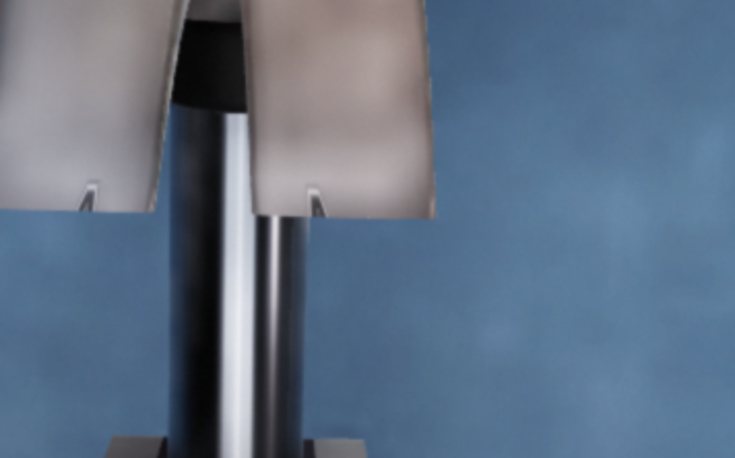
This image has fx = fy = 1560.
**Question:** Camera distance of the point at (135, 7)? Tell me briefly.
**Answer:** Close to 88 mm.

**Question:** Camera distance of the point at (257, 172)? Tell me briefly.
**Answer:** Close to 86 mm.

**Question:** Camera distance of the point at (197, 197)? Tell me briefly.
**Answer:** Close to 134 mm.

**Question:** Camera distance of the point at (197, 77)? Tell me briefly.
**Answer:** Close to 130 mm.

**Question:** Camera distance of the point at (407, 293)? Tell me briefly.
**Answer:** Close to 228 mm.

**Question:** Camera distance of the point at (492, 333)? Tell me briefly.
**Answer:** Close to 229 mm.

